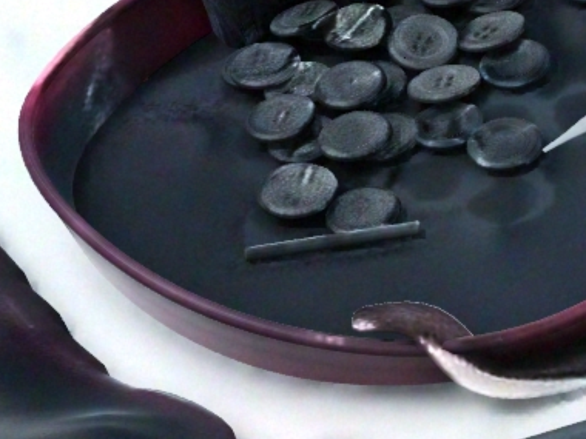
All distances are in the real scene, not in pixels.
How far do you reckon the spot at (111, 43) is from the spot at (528, 107)?
150 mm

How far do you reckon the spot at (421, 140) is from the spot at (8, 110)?
162 mm

How far do you reckon the spot at (303, 379) is from the spot at (333, 8)?
166 mm

distance camera the spot at (303, 379)
675 mm

From the camera, how far is the spot at (8, 110)?
807 mm

